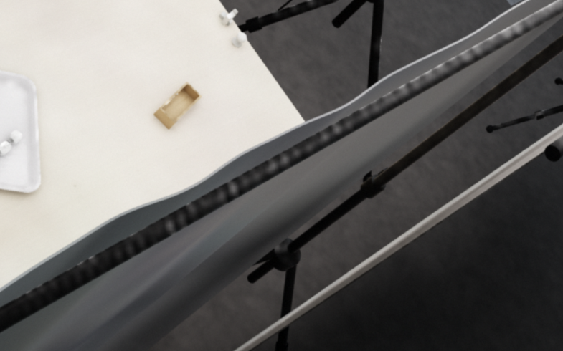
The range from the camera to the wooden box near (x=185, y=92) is two hundred sixty-nine centimetres.
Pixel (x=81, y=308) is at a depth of one hundred eighty centimetres.
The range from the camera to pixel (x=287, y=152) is one hundred forty-seven centimetres.
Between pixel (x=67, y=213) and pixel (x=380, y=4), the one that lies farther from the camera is pixel (x=380, y=4).
